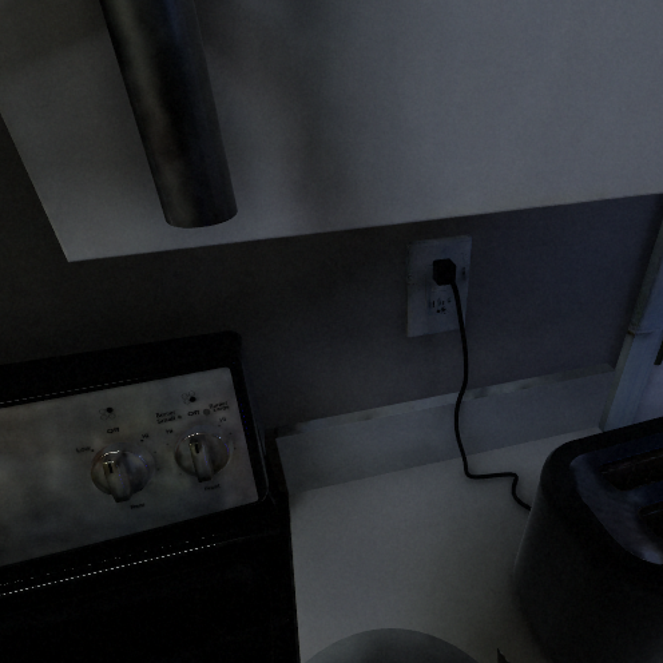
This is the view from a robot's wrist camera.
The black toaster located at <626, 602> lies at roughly 30 centimetres from the camera.
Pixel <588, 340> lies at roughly 59 centimetres from the camera.
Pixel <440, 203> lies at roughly 11 centimetres from the camera.
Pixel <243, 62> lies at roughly 9 centimetres from the camera.
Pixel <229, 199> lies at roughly 7 centimetres from the camera.
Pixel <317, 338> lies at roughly 53 centimetres from the camera.
